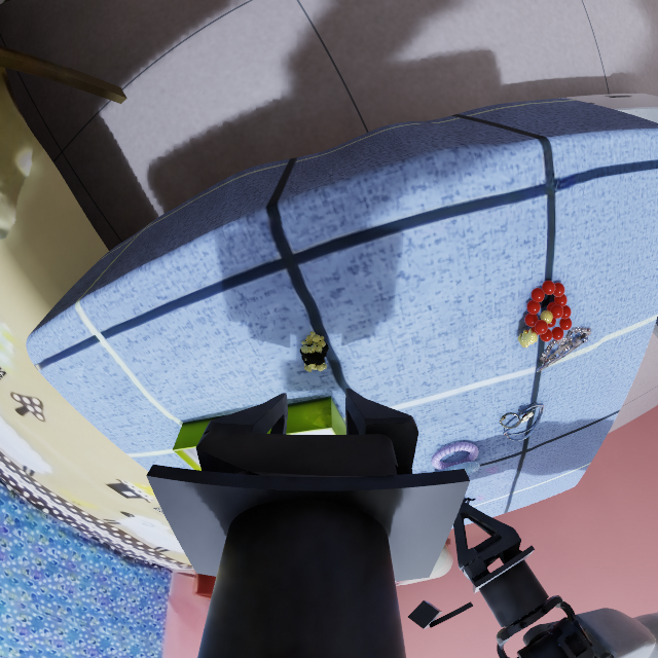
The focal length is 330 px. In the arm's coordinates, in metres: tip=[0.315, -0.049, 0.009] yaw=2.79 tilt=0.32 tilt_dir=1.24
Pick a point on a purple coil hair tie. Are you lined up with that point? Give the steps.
Purple coil hair tie: pixel (438, 454)
Going straight down, the gripper lands at: (317, 355)
Error right in the picture ≈ 0.125 m
Error up in the picture ≈ -0.150 m
Picture right, in the arm's axes = (cos(yaw), sin(yaw)) = (cos(2.79), sin(2.79)) = (-0.939, 0.344)
Picture up, in the arm's axes = (-sin(yaw), cos(yaw)) = (-0.344, -0.939)
Move = error right * picture right + error up * picture up = 0.125 * (-0.939, 0.344) + (-0.150) * (-0.344, -0.939) = (-0.066, 0.184) m
New position = tip + move = (0.315, -0.049) + (-0.066, 0.184) = (0.249, 0.135) m
Length of the move = sqrt((-0.066)^2 + 0.184^2) = 0.195 m
Lined up (within 0.02 m)? 0.195 >= 0.02, so no
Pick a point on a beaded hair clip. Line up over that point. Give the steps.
Beaded hair clip: pixel (577, 341)
Going straight down, the gripper lands at: (317, 355)
Error right in the picture ≈ 0.218 m
Error up in the picture ≈ 0.007 m
Picture right, in the arm's axes = (cos(yaw), sin(yaw)) = (cos(2.79), sin(2.79)) = (-0.939, 0.344)
Picture up, in the arm's axes = (-sin(yaw), cos(yaw)) = (-0.344, -0.939)
Move = error right * picture right + error up * picture up = 0.218 * (-0.939, 0.344) + 0.007 * (-0.344, -0.939) = (-0.207, 0.068) m
New position = tip + move = (0.315, -0.049) + (-0.207, 0.068) = (0.108, 0.019) m
Length of the move = sqrt((-0.207)^2 + 0.068^2) = 0.218 m
Lined up to begin with (within 0.02 m)? 0.218 >= 0.02, so no
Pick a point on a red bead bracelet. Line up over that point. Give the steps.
Red bead bracelet: pixel (552, 311)
Going straight down, the gripper lands at: (317, 355)
Error right in the picture ≈ 0.168 m
Error up in the picture ≈ 0.041 m
Picture right, in the arm's axes = (cos(yaw), sin(yaw)) = (cos(2.79), sin(2.79)) = (-0.939, 0.344)
Picture up, in the arm's axes = (-sin(yaw), cos(yaw)) = (-0.344, -0.939)
Move = error right * picture right + error up * picture up = 0.168 * (-0.939, 0.344) + 0.041 * (-0.344, -0.939) = (-0.172, 0.019) m
New position = tip + move = (0.315, -0.049) + (-0.172, 0.019) = (0.143, -0.030) m
Length of the move = sqrt((-0.172)^2 + 0.019^2) = 0.173 m
Lined up to begin with (within 0.02 m)? 0.173 >= 0.02, so no
